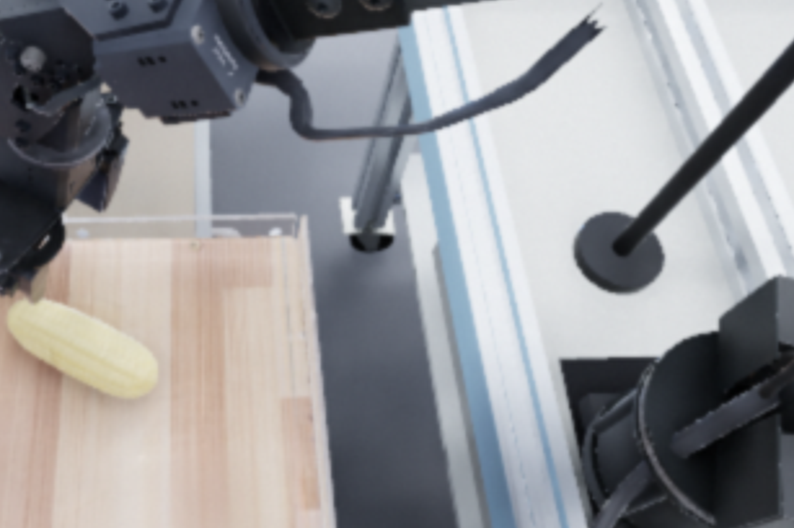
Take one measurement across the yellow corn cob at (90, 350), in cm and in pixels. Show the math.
True size ≈ 9.0 cm
Endpoints: (10, 310), (154, 382)
Apparent size = √((154 − 10)² + (382 − 310)²) = 161 px
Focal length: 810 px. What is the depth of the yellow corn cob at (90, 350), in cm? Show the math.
Depth = focal length × true size / apparent size = 810 × 9.0 / 161 = 45.3 cm
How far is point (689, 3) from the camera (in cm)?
63.7
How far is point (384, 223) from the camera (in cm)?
102.8
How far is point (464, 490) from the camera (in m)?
0.781
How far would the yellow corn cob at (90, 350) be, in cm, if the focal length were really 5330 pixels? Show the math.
Depth = focal length × true size / apparent size = 5330 × 9.0 / 161 = 298.0 cm
